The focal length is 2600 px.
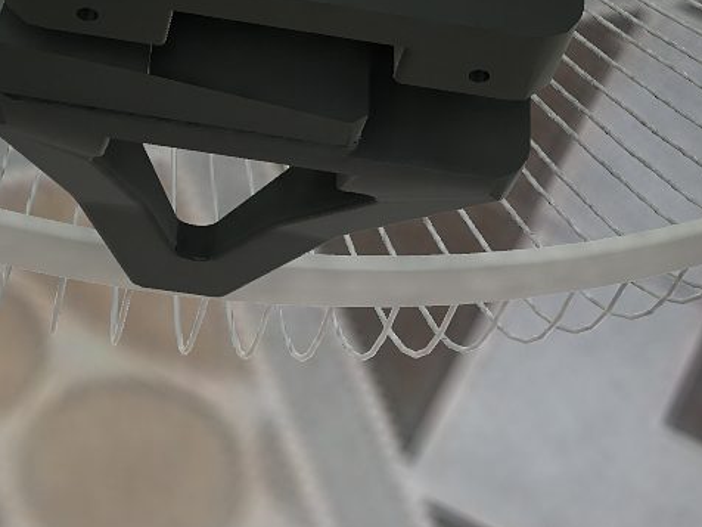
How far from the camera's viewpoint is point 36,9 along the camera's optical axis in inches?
11.46

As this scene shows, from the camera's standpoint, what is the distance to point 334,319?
0.490m

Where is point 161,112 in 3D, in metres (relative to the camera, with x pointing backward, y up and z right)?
(-0.308, 0.018, -0.022)

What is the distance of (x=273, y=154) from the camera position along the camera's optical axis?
12.32 inches

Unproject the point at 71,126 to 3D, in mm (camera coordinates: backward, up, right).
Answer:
(-309, 16, -33)

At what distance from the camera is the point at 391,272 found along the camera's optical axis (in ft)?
1.424

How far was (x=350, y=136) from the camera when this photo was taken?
1.017 feet

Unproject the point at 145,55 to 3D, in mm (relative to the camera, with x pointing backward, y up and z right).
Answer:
(-302, 24, -24)

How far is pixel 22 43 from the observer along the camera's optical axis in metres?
0.299

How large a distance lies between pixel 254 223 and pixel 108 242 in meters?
0.022

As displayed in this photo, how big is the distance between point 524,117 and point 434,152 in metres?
0.013

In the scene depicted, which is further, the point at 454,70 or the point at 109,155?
the point at 109,155

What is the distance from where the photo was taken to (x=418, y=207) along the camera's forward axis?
33.1cm

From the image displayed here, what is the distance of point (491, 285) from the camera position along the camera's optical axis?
0.442 m

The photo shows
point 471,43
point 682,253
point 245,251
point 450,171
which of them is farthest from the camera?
point 682,253

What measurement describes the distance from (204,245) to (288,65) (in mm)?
65

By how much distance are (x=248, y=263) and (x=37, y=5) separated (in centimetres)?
8.5

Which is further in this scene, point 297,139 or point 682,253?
point 682,253

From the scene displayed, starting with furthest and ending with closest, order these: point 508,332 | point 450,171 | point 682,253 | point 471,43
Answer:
point 508,332 → point 682,253 → point 450,171 → point 471,43

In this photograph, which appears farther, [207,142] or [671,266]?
[671,266]

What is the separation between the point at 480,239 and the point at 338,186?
0.193 m

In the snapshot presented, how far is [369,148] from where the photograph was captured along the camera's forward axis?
0.314m
